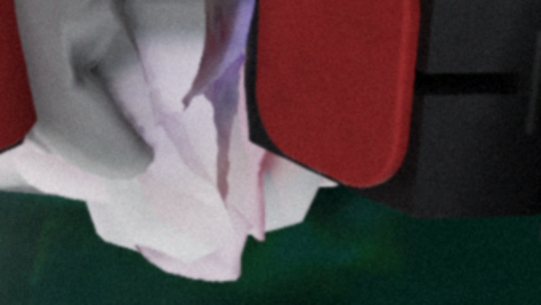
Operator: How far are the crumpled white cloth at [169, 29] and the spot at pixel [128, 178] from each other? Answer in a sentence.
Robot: It's about 24 mm.
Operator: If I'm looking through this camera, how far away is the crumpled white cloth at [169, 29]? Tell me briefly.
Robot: 133 mm or so.
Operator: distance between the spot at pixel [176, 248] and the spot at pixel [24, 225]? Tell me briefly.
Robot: About 207 mm, straight-line.
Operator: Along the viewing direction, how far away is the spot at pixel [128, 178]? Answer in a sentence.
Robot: It's about 139 mm away.
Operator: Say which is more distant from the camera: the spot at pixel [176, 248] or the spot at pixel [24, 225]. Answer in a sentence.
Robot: The spot at pixel [24, 225] is further away.
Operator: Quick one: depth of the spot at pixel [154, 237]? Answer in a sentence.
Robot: That's 147 mm.
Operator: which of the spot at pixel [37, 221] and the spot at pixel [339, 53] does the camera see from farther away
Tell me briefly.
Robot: The spot at pixel [37, 221].
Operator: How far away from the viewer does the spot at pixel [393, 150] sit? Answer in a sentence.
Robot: That's 122 mm.
